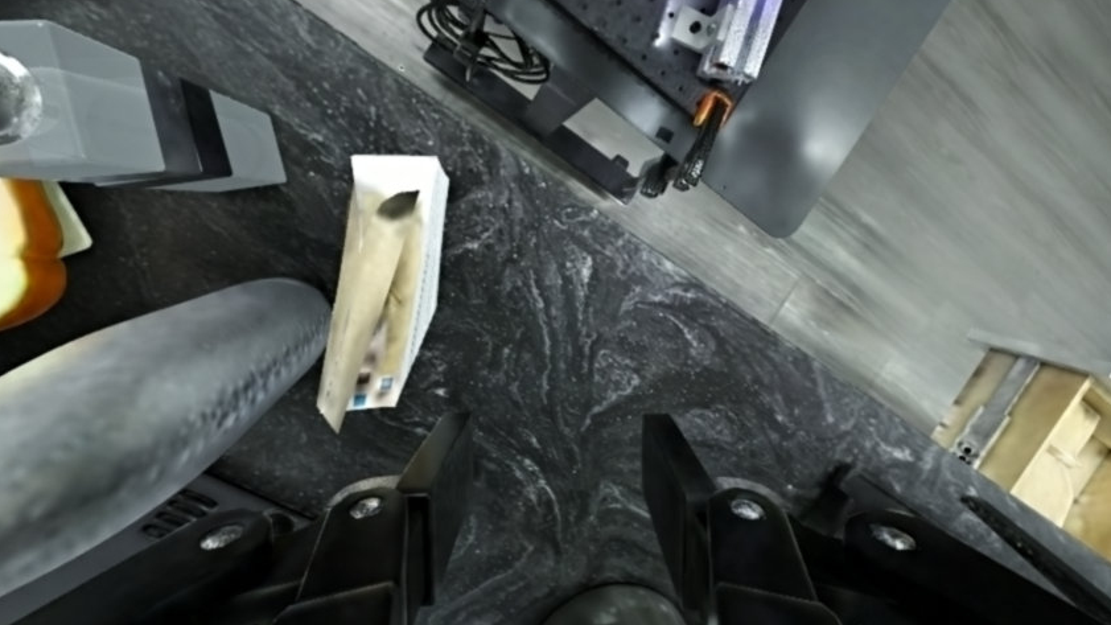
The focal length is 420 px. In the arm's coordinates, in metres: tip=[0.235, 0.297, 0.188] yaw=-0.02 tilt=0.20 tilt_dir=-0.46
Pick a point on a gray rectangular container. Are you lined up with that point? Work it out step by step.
Gray rectangular container: at (36, 83)
Where the gripper would land: (505, 286)
Gap right in the picture ~ -0.159 m
Gap up in the picture ~ 0.103 m
Picture right, in the arm's axes = (cos(yaw), sin(yaw)) = (cos(-0.02), sin(-0.02)) = (1.000, -0.020)
Picture up, in the arm's axes = (-sin(yaw), cos(yaw)) = (0.020, 1.000)
Move = gap right * picture right + gap up * picture up = -0.159 * (1.000, -0.020) + 0.103 * (0.020, 1.000) = (-0.157, 0.106) m
New position = tip + move = (0.235, 0.297) + (-0.157, 0.106) = (0.078, 0.403) m
Distance to move = sqrt((-0.157)**2 + 0.106**2) = 0.189 m
Lined up (within 0.02 m)? 0.189 >= 0.02, so no
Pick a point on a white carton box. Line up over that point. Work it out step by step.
White carton box: at (374, 267)
Where the gripper would land: (505, 286)
Gap right in the picture ~ -0.056 m
Gap up in the picture ~ 0.042 m
Picture right, in the arm's axes = (cos(yaw), sin(yaw)) = (cos(-0.02), sin(-0.02)) = (1.000, -0.020)
Picture up, in the arm's axes = (-sin(yaw), cos(yaw)) = (0.020, 1.000)
Move = gap right * picture right + gap up * picture up = -0.056 * (1.000, -0.020) + 0.042 * (0.020, 1.000) = (-0.055, 0.043) m
New position = tip + move = (0.235, 0.297) + (-0.055, 0.043) = (0.180, 0.340) m
Distance to move = sqrt((-0.055)**2 + 0.043**2) = 0.070 m
Lined up already (within 0.02 m)? 0.070 >= 0.02, so no
